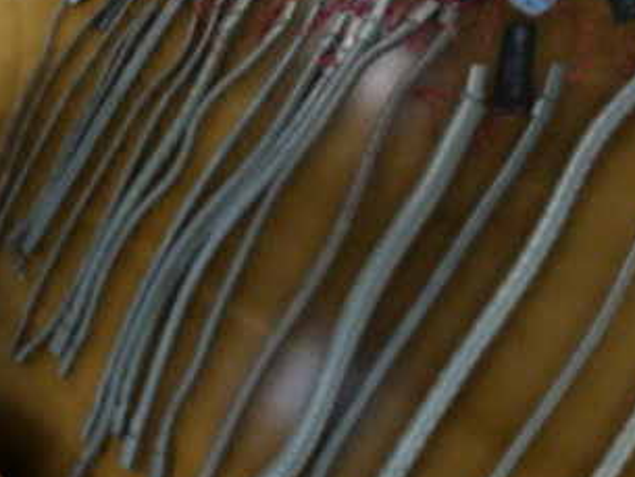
Input: What's the distance to the silver-grey bracelet near (386, 253) from the camera position? In centimetres, please. Return JSON.
Output: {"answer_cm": 17.8}
Input: What distance separates pixel (336, 421) from the camera? In centimetres, please. Return JSON.
Output: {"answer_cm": 17.8}
Input: Measure pixel (263, 357) to the silver-grey bracelet near (386, 253), straight line. In centimetres, please. Return JSON.
Output: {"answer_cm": 5.5}
Input: What distance is there between pixel (382, 259) and pixel (465, 340)? In centimetres, please. Return JSON.
Output: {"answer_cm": 3.7}
Input: Let me check the distance from pixel (504, 34) to pixel (600, 34). In centimetres, please. Return JSON.
Output: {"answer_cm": 3.5}
Input: how far away is pixel (504, 34) from the camera in this shot
In centimetres, please. Return JSON.
Output: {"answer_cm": 18.6}
Input: From this vantage point, how far off is pixel (382, 259)? In centimetres, please. Return JSON.
Output: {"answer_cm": 17.8}
